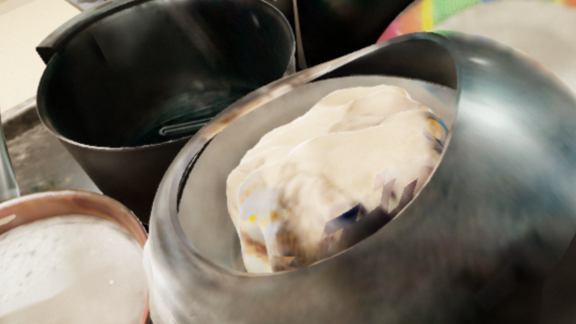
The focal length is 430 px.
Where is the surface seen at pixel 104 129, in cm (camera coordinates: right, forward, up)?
(-19.7, 46.2, 3.5)

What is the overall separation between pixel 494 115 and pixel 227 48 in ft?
1.292

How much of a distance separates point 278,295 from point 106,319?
209 millimetres

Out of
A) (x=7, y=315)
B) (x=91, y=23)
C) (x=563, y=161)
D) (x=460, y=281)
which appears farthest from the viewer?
(x=91, y=23)

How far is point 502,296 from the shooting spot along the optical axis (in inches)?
4.27

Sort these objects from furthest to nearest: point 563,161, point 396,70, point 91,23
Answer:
point 91,23 → point 396,70 → point 563,161

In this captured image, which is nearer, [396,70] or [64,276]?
[396,70]

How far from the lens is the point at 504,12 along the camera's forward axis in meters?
0.349

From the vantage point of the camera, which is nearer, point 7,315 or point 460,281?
point 460,281

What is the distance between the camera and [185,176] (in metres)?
0.216

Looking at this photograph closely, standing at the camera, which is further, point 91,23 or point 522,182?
point 91,23

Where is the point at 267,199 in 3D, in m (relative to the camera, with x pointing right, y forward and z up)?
(-0.007, 0.155, -0.014)

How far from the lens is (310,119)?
20.3 cm

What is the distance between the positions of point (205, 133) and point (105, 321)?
0.154 m

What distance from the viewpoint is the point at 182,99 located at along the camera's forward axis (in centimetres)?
52.2

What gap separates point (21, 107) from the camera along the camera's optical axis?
1.722 ft

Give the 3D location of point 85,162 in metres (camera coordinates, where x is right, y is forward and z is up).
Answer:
(-0.156, 0.335, 0.000)

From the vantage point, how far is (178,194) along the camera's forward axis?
21.3 cm

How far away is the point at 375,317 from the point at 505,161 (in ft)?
0.193

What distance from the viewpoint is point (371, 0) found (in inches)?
15.31

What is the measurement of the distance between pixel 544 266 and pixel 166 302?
12.6 cm

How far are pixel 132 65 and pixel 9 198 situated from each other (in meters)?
0.192

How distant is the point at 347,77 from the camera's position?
255 mm
